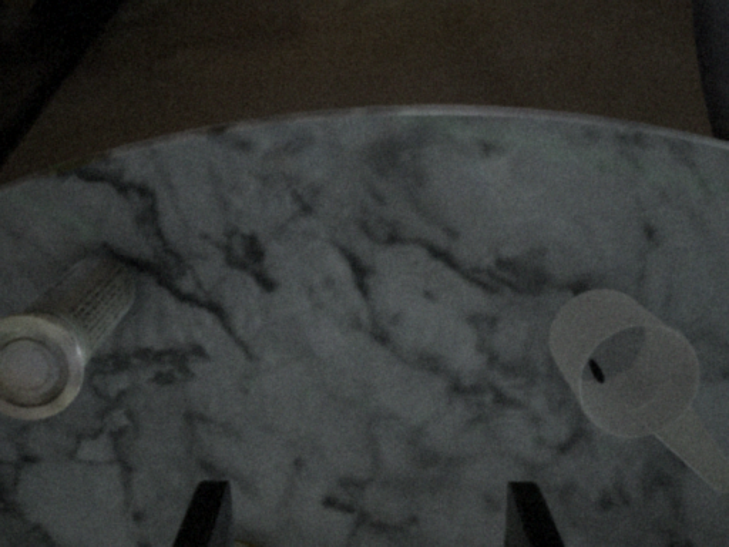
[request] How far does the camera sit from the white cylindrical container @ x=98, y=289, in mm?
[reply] 299 mm
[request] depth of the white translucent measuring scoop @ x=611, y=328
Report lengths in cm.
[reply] 30.4 cm
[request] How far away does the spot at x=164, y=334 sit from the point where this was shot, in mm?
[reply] 346 mm
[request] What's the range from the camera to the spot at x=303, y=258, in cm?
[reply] 33.9 cm
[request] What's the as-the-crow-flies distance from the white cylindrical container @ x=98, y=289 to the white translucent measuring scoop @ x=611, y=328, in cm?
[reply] 19.3 cm
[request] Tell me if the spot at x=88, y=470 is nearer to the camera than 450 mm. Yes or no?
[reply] yes
